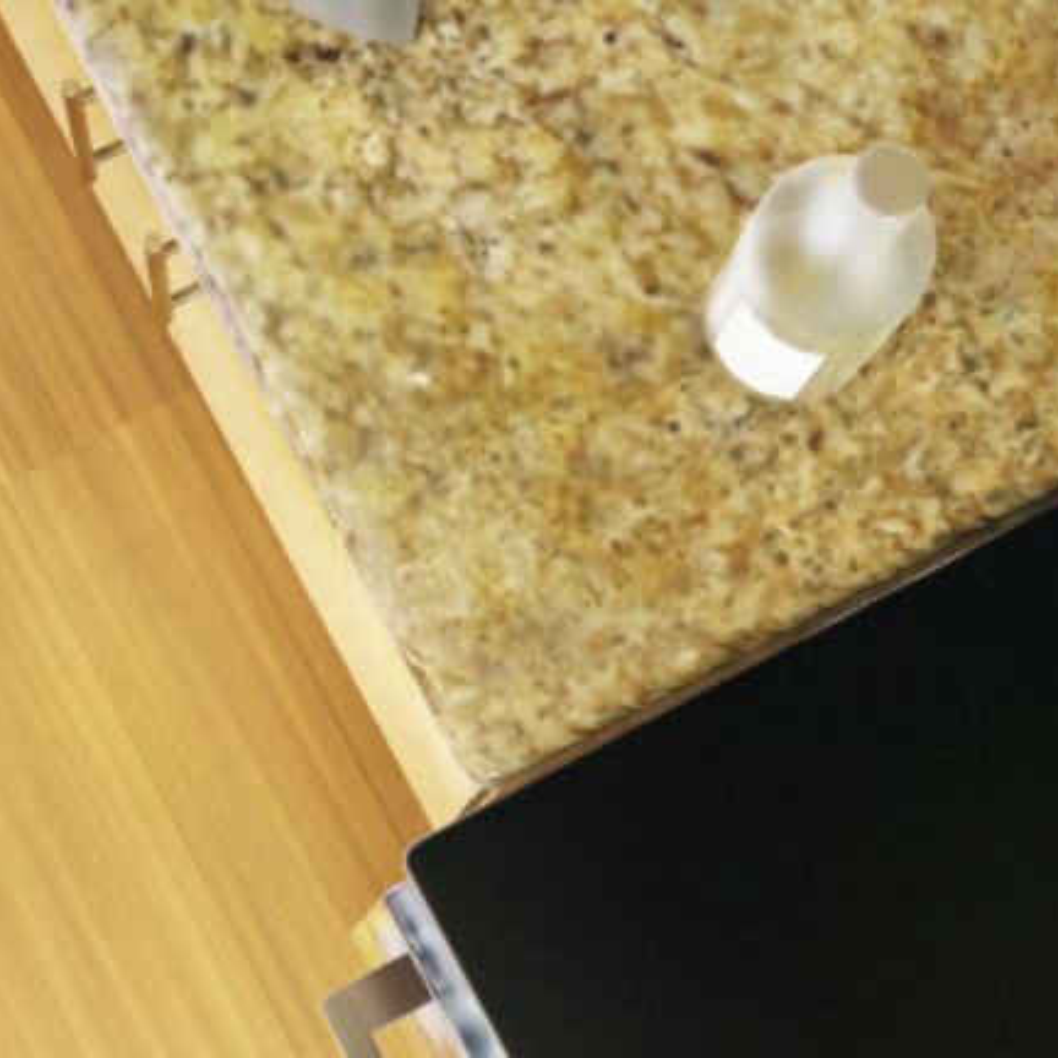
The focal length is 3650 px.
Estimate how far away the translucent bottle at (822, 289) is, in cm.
149.7
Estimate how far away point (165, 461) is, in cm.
253.1
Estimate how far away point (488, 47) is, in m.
1.67
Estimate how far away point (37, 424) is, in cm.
253.5
